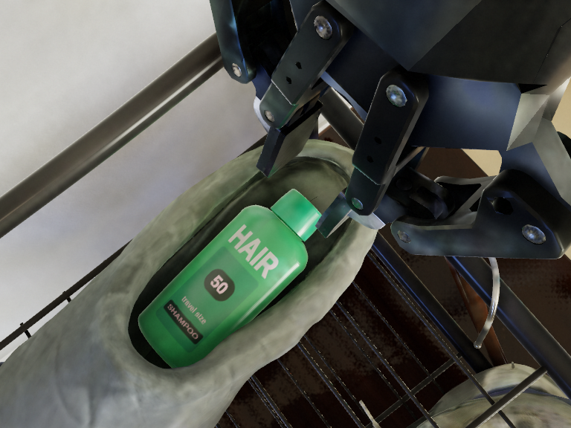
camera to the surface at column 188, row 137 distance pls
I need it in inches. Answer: 38.5 inches
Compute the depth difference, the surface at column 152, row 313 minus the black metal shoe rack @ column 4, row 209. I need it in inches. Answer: 1.7 inches
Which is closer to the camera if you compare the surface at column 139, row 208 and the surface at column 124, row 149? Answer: The surface at column 124, row 149
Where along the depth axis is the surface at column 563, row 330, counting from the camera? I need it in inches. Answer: 22.7 inches
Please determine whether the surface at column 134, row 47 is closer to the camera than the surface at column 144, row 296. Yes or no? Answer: No
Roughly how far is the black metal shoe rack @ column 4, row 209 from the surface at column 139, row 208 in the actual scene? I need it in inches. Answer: 35.8 inches
